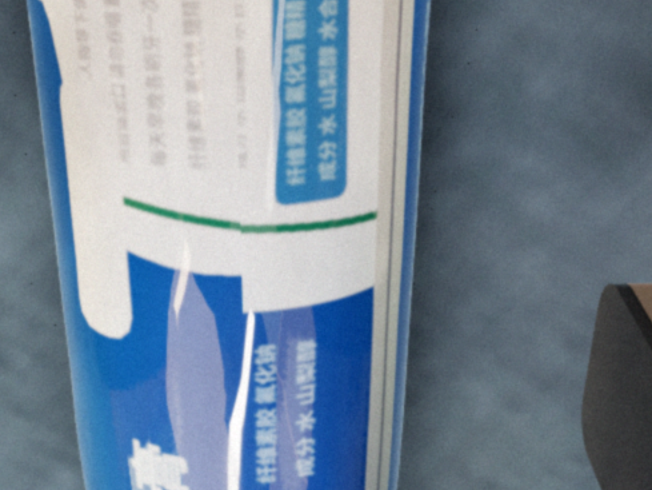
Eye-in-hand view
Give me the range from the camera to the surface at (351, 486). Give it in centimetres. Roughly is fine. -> It's 13 centimeters away.
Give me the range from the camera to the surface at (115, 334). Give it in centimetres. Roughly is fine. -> It's 12 centimeters away.
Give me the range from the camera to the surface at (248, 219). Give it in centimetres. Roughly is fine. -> It's 11 centimeters away.
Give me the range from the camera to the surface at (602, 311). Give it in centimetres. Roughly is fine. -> It's 12 centimeters away.
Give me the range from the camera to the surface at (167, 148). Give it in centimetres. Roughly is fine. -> It's 11 centimeters away.
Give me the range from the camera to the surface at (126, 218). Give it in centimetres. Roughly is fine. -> It's 11 centimeters away.
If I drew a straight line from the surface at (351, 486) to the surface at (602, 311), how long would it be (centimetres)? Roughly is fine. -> That's roughly 3 centimeters.
